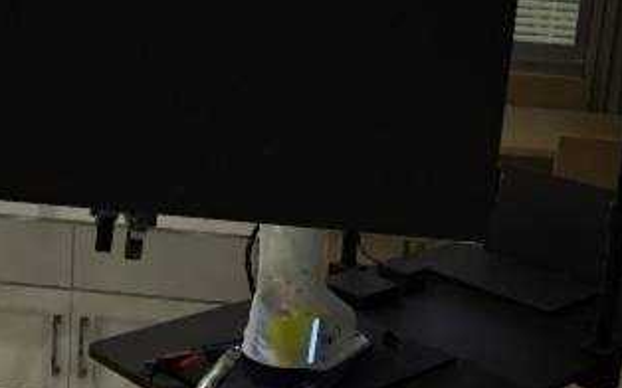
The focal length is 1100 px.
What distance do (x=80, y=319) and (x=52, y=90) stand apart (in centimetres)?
192.2

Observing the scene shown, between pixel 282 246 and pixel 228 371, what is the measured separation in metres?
0.400

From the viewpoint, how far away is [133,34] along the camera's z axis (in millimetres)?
710

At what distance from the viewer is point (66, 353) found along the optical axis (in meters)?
2.597

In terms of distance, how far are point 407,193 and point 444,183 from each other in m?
0.025

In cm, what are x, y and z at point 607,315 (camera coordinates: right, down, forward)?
(53.8, 22.1, 204.8)

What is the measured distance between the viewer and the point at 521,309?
2.286 meters

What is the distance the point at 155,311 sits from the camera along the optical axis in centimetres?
256.2

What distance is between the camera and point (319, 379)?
5.941ft

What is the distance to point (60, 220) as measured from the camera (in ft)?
8.303

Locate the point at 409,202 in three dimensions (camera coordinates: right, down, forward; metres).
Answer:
(0.065, 0.006, 0.734)

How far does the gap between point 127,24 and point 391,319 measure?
152.9 centimetres

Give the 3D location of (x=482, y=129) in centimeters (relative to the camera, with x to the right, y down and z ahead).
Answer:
(11.1, -4.2, 72.0)

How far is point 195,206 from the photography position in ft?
2.425

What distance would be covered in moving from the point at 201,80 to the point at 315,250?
1060 mm

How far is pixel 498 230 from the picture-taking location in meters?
2.582

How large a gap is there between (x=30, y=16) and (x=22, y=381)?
2.068 meters

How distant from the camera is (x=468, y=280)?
2380 millimetres
